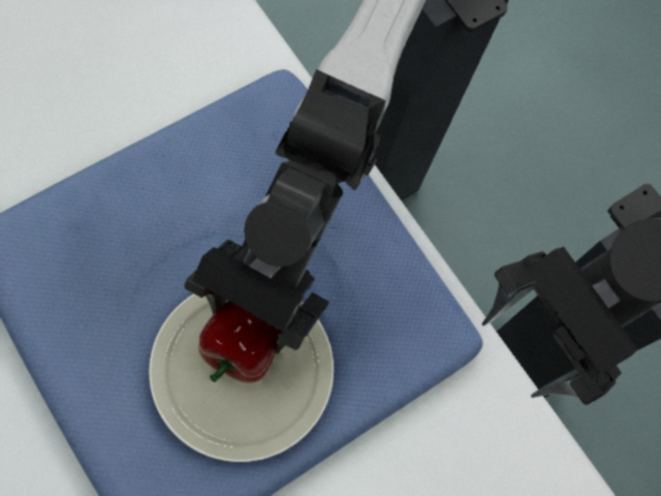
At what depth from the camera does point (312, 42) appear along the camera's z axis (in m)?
1.962

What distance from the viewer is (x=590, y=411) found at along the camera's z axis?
1.728 meters

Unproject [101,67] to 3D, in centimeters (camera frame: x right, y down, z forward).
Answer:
(-29.1, -22.9, 107.3)

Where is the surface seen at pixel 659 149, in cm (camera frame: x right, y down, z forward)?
(76.0, -22.8, 195.1)

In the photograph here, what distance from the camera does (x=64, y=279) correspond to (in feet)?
3.052

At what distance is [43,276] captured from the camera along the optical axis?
36.59 inches

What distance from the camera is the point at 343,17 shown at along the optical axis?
6.540 feet

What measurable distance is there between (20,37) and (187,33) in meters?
0.211

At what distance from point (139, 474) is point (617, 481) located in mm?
1145

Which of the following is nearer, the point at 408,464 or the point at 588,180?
the point at 408,464

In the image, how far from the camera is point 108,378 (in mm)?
899

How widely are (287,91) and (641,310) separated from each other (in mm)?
536

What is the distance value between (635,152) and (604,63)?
23.7 centimetres

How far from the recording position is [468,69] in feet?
4.486

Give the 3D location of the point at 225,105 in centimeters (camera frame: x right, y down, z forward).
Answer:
(-12.7, -17.2, 102.2)

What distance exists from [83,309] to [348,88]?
1.304ft

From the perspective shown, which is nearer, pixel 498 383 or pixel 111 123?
pixel 498 383

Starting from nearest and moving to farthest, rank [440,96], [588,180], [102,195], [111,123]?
[102,195], [111,123], [440,96], [588,180]

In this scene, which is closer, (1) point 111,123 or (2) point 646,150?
(1) point 111,123

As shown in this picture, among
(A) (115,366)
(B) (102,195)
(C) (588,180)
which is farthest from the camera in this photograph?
(C) (588,180)

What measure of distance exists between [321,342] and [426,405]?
151 millimetres

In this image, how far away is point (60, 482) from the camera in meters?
0.903

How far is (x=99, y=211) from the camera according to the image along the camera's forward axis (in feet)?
3.151
